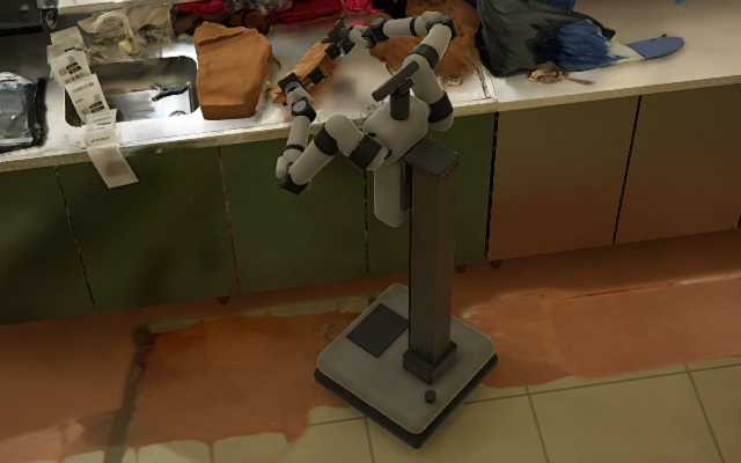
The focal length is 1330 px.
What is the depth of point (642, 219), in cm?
500.2
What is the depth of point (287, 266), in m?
4.881
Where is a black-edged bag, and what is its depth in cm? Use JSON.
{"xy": [6, 151], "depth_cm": 429.5}
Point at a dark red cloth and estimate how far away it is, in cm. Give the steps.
Location: (327, 10)
Edges: (272, 15), (342, 5)
Span in pixels = sqrt((342 - 272)^2 + (15 - 5)^2) = 71 px
Physical span ≈ 25.3 cm
Depth = focal length * physical span / span in pixels = 1330 * 25.3 / 71 = 473.9 cm
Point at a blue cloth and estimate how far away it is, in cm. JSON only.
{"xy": [578, 46], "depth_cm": 447.0}
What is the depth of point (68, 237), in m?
4.584
